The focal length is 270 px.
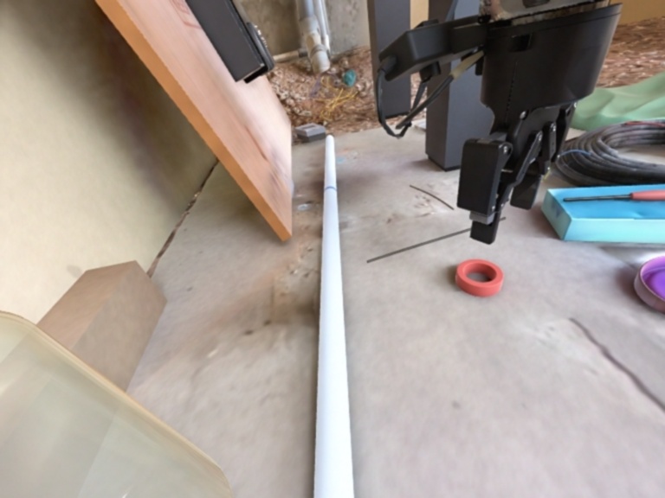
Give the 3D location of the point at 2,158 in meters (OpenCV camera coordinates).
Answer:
(-0.362, -0.099, 0.293)

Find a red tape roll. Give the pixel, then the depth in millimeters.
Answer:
(469, 284), 305 millimeters

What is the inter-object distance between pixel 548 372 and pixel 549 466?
75 mm

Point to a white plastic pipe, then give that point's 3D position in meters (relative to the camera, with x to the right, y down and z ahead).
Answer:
(330,431), at (-0.002, 0.138, 0.201)

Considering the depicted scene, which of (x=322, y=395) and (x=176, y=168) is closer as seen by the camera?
(x=322, y=395)

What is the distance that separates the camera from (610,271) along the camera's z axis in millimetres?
304

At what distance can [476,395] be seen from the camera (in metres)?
0.228

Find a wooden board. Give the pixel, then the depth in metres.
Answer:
(200, 68), 0.388 metres

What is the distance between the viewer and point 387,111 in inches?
40.07

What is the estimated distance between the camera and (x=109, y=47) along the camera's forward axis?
53.9 cm

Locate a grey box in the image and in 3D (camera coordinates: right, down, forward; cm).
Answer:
(311, 134), at (-7.7, -41.5, 96.7)

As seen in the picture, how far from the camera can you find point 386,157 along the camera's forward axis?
73.1cm

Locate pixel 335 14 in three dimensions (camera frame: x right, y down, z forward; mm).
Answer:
(16, -1235, 1406)

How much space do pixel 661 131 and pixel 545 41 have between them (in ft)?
1.919

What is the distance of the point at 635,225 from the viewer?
318 millimetres

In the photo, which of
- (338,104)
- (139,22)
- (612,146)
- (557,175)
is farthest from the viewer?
(338,104)

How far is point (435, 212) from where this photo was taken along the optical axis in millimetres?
469

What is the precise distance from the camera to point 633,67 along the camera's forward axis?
3.331 ft

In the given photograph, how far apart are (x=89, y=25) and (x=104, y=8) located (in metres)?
0.377

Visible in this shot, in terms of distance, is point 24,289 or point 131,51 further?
point 131,51

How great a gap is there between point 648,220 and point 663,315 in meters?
0.124
